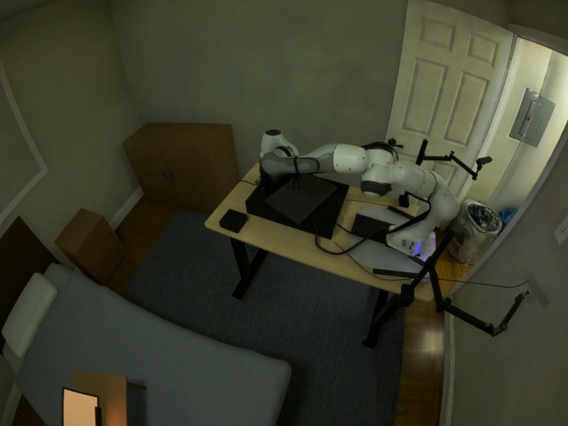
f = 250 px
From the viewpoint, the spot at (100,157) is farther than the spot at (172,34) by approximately 0.38 m.
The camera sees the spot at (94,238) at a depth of 1.73 m.
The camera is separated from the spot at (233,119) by 2.22 m.
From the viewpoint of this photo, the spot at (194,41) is 1.71 m away.
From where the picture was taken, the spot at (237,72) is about 1.86 m away.
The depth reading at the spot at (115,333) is 1.14 m.
